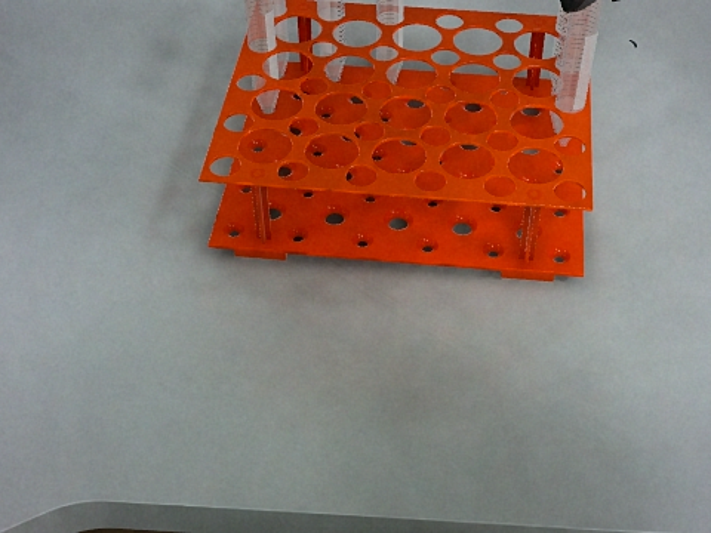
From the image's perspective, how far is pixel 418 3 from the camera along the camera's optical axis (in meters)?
0.820

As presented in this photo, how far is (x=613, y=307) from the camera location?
620 millimetres

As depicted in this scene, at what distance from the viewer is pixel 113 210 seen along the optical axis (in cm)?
67.9

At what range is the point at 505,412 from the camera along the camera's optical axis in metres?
0.574

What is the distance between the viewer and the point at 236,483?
549mm

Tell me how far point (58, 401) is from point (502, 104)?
0.328 m

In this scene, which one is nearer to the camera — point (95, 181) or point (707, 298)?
point (707, 298)

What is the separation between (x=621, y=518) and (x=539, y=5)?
1.364 ft

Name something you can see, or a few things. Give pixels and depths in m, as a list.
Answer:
- orange test tube rack (402,185): 0.604 m

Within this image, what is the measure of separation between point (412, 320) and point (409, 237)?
5.4 centimetres

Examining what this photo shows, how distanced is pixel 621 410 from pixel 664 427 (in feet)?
0.072

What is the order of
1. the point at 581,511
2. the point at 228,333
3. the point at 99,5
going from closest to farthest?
the point at 581,511 < the point at 228,333 < the point at 99,5

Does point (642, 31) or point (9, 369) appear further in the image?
point (642, 31)

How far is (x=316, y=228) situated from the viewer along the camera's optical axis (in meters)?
0.652

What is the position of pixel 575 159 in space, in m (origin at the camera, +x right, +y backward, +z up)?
(0.118, -0.617, 0.057)

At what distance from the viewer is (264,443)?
0.564 meters

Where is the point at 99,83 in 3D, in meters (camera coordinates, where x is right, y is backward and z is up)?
(-0.167, -0.762, 0.120)

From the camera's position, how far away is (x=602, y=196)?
680mm
